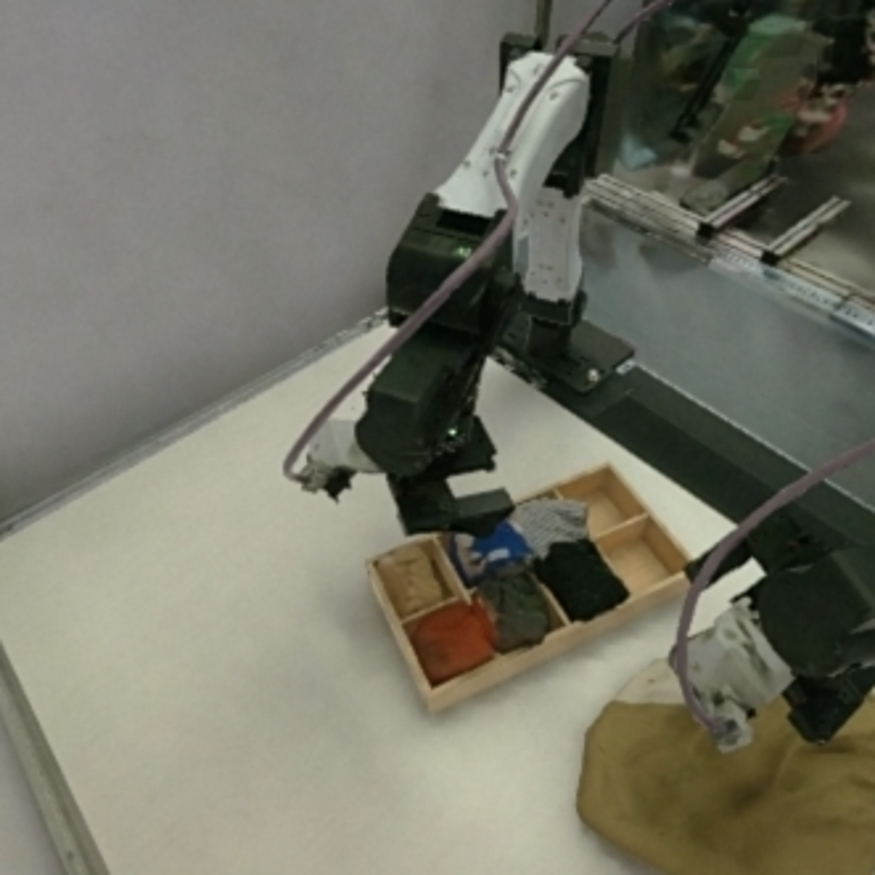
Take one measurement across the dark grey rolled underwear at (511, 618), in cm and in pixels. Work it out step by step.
Physical size ≈ 7.5 cm
Edges: (500, 576), (520, 650)
Size in pixels = √((520 − 500)² + (650 − 576)²) = 77 px
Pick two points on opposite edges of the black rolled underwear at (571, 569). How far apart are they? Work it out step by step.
Physical size ≈ 8.5 cm
Edges: (552, 542), (604, 613)
Size in pixels = √((604 − 552)² + (613 − 542)²) = 88 px
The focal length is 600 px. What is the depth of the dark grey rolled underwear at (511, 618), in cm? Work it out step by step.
Distance from the camera = focal length × physical size / size in pixels = 600 × 7.5 / 77 = 58.4 cm
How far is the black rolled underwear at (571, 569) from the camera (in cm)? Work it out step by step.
Distance from the camera = focal length × physical size / size in pixels = 600 × 8.5 / 88 = 58.0 cm
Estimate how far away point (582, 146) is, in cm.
52.2
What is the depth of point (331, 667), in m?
0.62
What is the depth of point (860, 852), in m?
0.49
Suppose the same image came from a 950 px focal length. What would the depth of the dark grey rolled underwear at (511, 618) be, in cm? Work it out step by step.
Distance from the camera = focal length × physical size / size in pixels = 950 × 7.5 / 77 = 92.5 cm
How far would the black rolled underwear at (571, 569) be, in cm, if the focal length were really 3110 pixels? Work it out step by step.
Distance from the camera = focal length × physical size / size in pixels = 3110 × 8.5 / 88 = 300.4 cm
